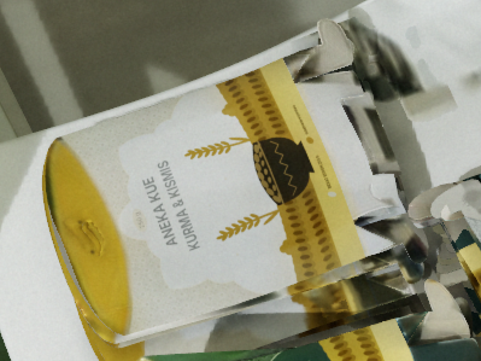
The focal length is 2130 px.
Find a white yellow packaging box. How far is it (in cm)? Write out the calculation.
Location: (268, 181)
Edge pixels: (66, 266), (386, 135)
Size in pixels = √((386 - 66)² + (266 - 135)²) = 346 px
Actual size ≈ 22.8 cm
Depth = focal length × actual size / size in pixels = 2130 × 22.8 / 346 = 140.4 cm
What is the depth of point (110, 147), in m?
1.42
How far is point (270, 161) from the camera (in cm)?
140.1
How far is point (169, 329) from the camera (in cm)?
138.1
